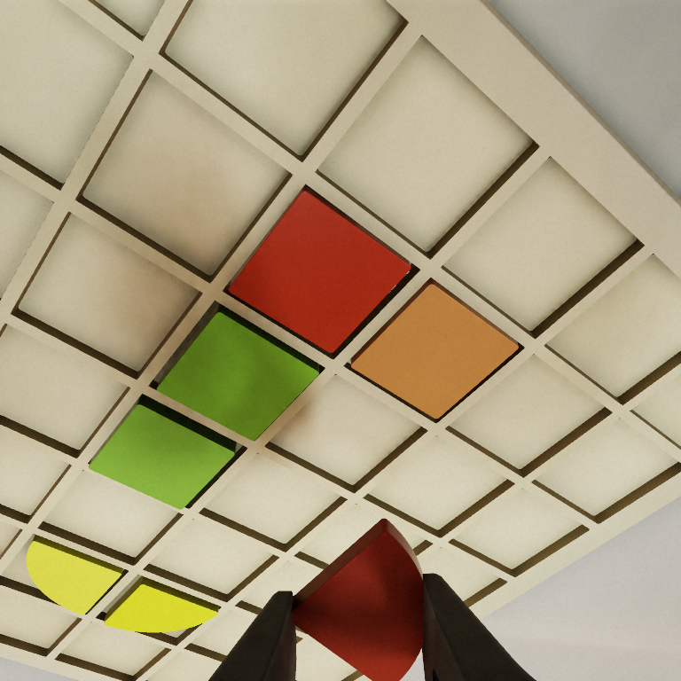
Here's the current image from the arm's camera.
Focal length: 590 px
> wrist view, how much up or down to line the jaws with the orange square tile near (450, 336)?
up: 4.2 centimeters
> Tell me the gap between the fingertips and the yellow quarter round tile near (65, 568).
approximately 9.4 centimeters
> Current distance from fingertips to the red square tile near (340, 281)?
approximately 6.0 centimeters
> From the wrist camera, does the orange square tile near (450, 336) show up left or right of the gripper?
right
> How far must you still advance to be level with the orange square tile near (450, 336)?
approximately 2.9 centimeters
